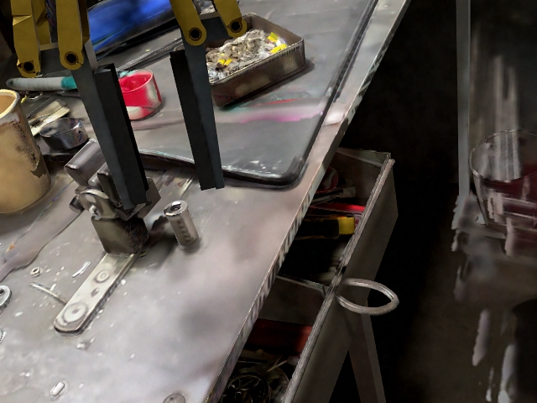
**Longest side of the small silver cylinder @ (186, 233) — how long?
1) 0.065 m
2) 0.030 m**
2

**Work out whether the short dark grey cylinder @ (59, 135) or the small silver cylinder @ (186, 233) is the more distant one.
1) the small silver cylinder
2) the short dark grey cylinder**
2

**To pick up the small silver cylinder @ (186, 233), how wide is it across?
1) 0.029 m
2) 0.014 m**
2

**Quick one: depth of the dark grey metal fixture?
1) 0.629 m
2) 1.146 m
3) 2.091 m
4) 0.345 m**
4

